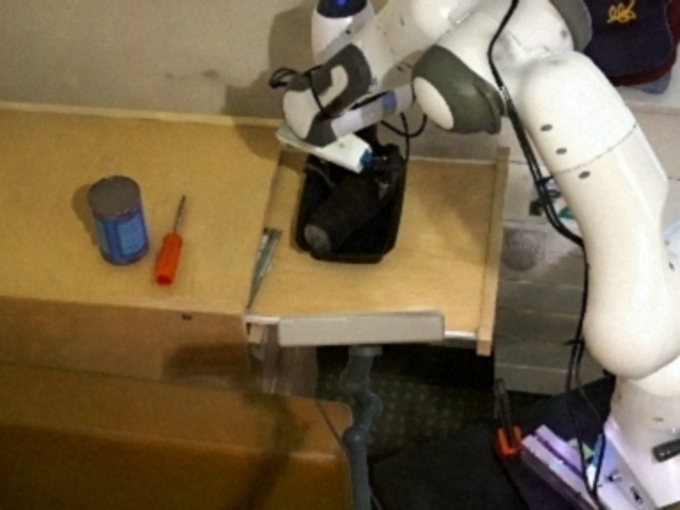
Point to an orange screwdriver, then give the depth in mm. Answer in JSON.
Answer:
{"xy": [169, 241], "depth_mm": 2599}

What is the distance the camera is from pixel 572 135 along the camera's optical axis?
6.227 feet

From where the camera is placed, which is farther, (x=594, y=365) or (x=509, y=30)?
(x=594, y=365)

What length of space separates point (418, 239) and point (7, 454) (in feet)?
2.212

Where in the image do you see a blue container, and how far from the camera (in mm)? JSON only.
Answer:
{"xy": [108, 209], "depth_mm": 2535}

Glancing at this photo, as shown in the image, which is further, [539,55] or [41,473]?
[41,473]

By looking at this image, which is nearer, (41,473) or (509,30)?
(509,30)

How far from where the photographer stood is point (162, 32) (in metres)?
2.821

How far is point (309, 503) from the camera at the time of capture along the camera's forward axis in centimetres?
250.3

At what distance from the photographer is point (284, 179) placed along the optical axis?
9.057 feet

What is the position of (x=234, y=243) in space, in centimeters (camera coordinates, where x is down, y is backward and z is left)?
(-1.7, -263.0, 15.5)

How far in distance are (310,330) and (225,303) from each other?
69.2 centimetres

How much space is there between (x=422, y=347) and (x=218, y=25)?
808mm

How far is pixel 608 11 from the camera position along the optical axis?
2691mm

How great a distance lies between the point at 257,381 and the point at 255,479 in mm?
220

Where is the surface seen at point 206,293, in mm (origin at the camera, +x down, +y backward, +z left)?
(55, -2570, 192)

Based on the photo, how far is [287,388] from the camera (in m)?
2.898

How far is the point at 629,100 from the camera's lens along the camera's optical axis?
2.729m

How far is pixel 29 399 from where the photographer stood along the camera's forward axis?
250.4 centimetres
